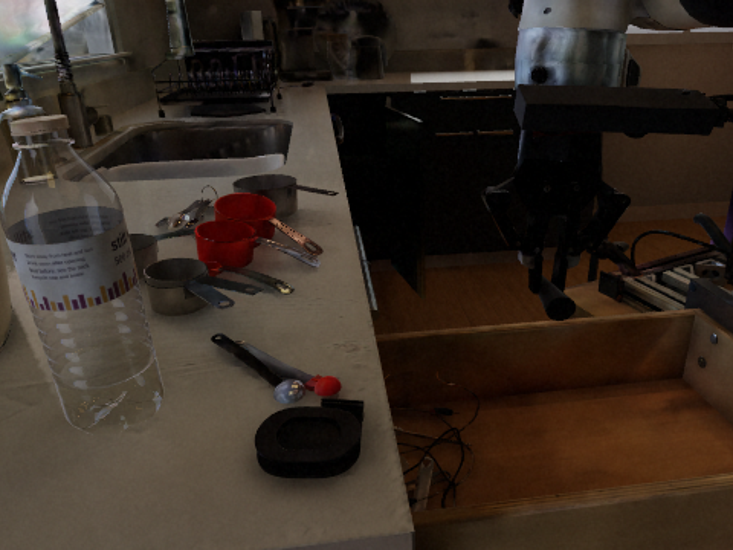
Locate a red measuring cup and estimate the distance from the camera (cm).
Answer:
(231, 245), 63.5 cm

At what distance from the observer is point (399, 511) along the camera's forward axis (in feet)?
1.06

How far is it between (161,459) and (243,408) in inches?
2.49

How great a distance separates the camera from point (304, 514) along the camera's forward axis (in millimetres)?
324

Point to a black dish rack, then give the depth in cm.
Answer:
[235, 58], 204.4 cm

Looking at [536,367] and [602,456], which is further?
[536,367]

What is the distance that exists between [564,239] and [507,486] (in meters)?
0.23

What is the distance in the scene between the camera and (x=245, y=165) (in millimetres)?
1362

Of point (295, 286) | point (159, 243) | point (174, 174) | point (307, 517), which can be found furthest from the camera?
point (174, 174)

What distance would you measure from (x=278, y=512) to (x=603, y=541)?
0.25 m

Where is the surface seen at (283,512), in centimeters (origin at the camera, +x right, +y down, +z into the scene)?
(-4.5, 12.9, 32.6)

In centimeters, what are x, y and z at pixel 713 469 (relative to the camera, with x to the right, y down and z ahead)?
(33.1, 18.6, 54.6)

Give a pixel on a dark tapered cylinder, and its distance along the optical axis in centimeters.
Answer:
(564, 309), 52.6 centimeters

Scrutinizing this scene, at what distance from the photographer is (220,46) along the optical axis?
2026 millimetres

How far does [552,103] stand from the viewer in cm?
40.6

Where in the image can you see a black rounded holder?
(303, 430)

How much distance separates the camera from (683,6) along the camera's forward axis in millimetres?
421

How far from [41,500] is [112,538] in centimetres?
5.9

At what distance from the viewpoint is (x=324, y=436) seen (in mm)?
366

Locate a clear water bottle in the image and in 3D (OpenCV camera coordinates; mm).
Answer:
(57,229), at (-166, -24, 331)

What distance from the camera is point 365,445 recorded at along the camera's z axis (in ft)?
1.23

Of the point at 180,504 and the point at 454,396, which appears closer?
the point at 180,504
